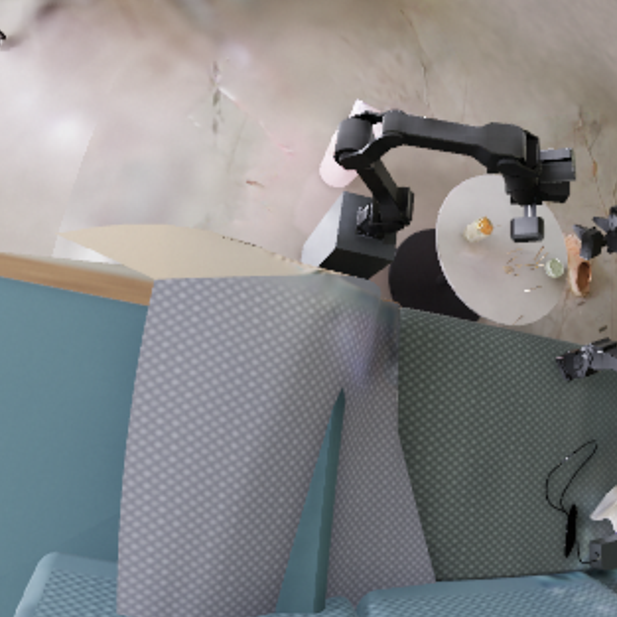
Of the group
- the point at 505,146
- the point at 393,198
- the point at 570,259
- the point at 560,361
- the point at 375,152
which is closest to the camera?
the point at 505,146

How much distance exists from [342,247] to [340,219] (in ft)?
0.21

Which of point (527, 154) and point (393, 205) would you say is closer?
point (527, 154)

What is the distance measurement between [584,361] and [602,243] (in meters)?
0.30

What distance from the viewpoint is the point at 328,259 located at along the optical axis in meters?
1.23

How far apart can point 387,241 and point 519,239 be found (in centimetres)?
35.5

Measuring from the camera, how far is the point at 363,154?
0.80m

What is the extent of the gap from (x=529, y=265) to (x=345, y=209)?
1.632ft

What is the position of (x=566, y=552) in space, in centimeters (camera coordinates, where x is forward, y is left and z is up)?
(110.7, -62.8, -62.3)

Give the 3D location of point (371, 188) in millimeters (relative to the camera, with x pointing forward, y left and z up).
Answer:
(951, -112, 222)

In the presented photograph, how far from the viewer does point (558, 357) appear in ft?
3.96

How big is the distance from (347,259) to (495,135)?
52.5cm

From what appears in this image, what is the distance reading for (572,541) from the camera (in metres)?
1.11

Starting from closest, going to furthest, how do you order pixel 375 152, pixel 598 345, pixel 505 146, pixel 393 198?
1. pixel 505 146
2. pixel 375 152
3. pixel 393 198
4. pixel 598 345

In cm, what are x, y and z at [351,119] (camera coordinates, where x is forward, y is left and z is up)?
(81.8, -6.1, 30.7)

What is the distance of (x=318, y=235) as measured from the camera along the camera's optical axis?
4.500 feet

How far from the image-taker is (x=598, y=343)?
1079 mm

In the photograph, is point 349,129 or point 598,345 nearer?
point 349,129

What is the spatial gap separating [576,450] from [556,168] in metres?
0.78

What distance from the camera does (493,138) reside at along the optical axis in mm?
748

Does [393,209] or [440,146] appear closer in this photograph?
[440,146]

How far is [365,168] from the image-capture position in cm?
85.1

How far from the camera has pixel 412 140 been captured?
0.77 m
